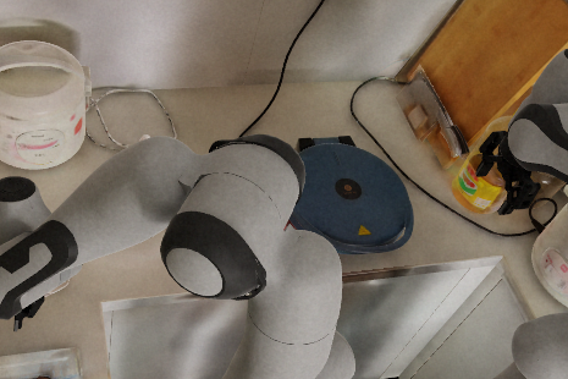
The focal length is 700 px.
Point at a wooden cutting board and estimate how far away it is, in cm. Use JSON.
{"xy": [495, 31], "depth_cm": 165.2}
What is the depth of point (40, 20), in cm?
156.5
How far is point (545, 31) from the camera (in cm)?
152.9
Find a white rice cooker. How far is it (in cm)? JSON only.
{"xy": [25, 83], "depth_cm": 146.2}
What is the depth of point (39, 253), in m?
0.878
